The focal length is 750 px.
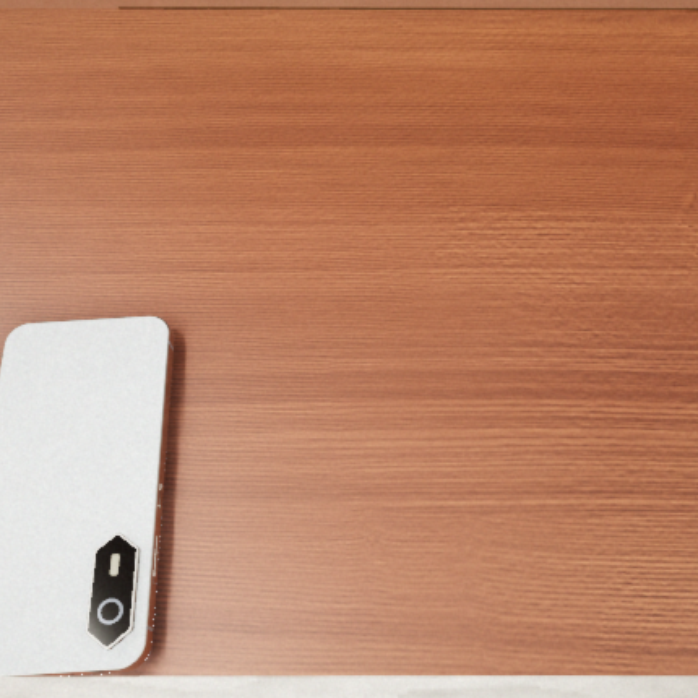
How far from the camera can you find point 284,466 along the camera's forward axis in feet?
0.979

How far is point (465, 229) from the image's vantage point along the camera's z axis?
0.352 metres

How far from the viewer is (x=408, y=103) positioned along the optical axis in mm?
395

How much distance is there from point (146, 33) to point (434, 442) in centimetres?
28.5

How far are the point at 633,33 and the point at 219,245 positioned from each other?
247 millimetres

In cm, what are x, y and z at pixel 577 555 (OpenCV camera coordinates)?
(8.7, 7.8, 27.0)

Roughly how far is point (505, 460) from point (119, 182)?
0.231 m

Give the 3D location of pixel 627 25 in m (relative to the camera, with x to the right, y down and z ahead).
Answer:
(0.149, -0.170, 0.413)

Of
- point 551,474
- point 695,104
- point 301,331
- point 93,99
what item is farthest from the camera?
point 93,99

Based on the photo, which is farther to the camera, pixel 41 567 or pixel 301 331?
pixel 301 331

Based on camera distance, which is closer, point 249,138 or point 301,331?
point 301,331

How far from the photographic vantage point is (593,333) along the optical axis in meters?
0.319

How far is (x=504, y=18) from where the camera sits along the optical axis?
0.422 meters

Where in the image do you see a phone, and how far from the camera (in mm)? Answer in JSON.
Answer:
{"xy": [104, 395], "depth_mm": 311}

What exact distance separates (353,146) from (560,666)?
0.259 m

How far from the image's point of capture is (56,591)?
27.1 centimetres

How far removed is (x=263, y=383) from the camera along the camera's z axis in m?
0.319

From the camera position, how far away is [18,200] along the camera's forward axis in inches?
14.97
